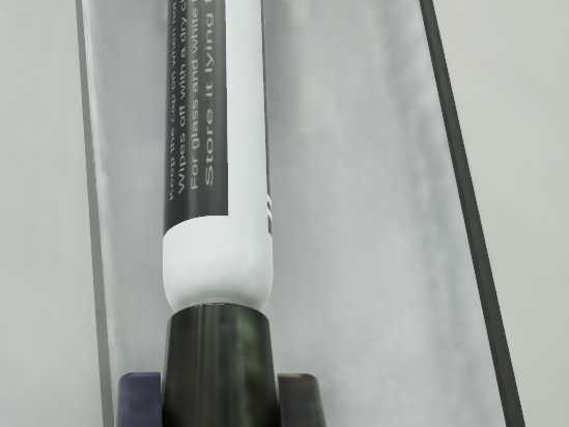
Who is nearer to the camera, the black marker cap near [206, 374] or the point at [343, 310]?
the black marker cap near [206, 374]

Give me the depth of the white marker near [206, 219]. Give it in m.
0.160 m

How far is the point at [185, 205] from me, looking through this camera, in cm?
16.2 cm

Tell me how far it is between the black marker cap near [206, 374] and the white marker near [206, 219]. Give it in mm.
25 mm

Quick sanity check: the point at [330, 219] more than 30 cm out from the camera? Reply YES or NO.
NO

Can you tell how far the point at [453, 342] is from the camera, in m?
0.179 m

